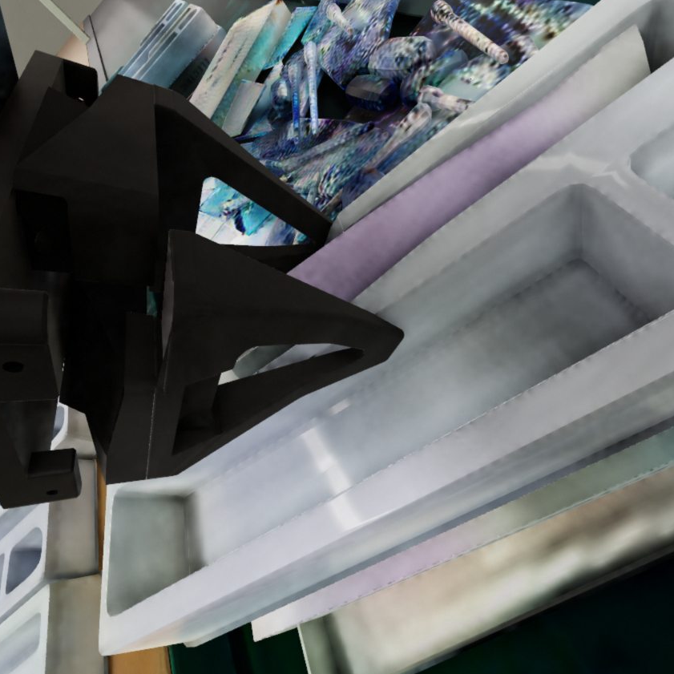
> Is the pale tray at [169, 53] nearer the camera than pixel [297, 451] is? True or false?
false
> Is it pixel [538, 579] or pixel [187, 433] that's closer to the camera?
Of pixel [538, 579] and pixel [187, 433], the lower depth value goes to pixel [187, 433].
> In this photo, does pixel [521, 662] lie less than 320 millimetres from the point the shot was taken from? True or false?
true
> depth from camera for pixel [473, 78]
The camera is separated from pixel [473, 78] by 262 millimetres.
